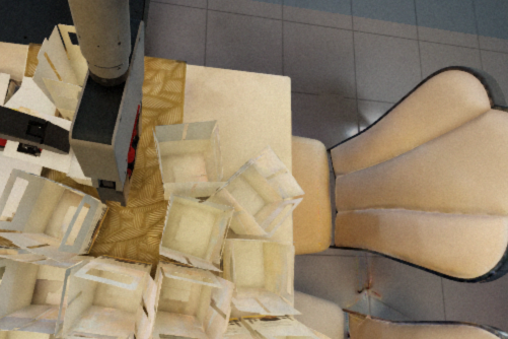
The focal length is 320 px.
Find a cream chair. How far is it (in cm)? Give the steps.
Position in the image: (413, 204)
Endpoints: (408, 265), (441, 69)
Apparent span = sqrt((441 - 408)^2 + (265 - 69)^2) = 199 px
Real span ≈ 44.0 cm
Distance from the camera = focal length * real span / apparent span = 320 * 44.0 / 199 = 70.8 cm
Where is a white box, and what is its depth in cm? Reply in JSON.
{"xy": [200, 175], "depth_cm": 73.3}
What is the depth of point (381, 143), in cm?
83.6
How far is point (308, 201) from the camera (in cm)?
102.8
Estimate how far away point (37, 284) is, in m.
0.636
